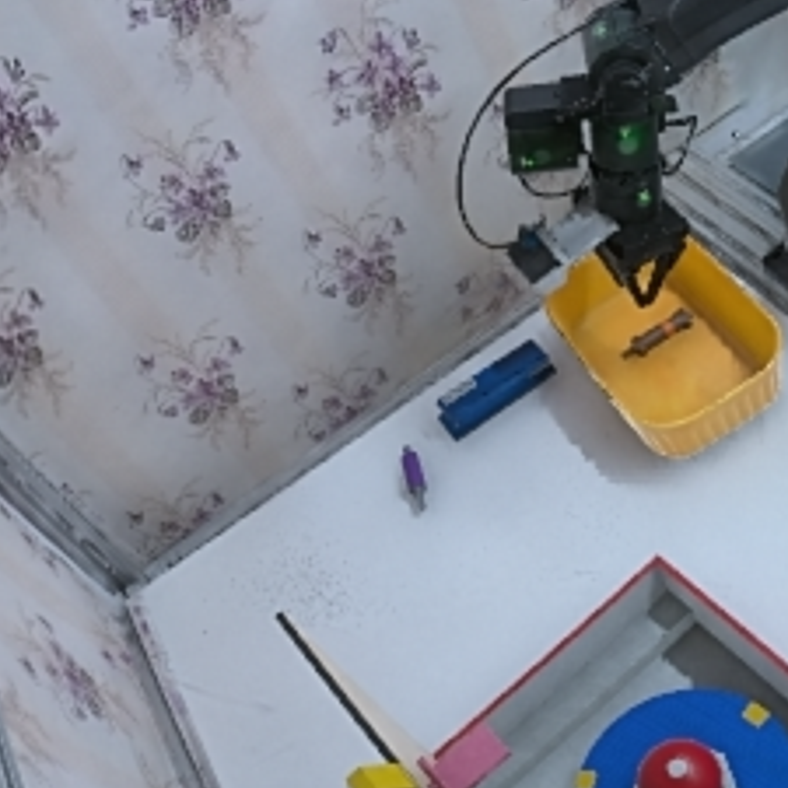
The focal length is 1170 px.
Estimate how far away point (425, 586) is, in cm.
106.7
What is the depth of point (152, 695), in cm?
110.6
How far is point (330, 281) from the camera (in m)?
1.204
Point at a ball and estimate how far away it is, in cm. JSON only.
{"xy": [674, 782], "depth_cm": 77.7}
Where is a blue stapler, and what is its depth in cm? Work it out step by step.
Location: (537, 365)
Opposite edges: (441, 424), (547, 353)
Size in the image = √((547 − 441)² + (424 − 353)²) = 128 px
Actual size ≈ 12.9 cm
Distance from the camera = focal length × actual size ÷ size in the image = 1170 × 12.9 ÷ 128 = 117.9 cm
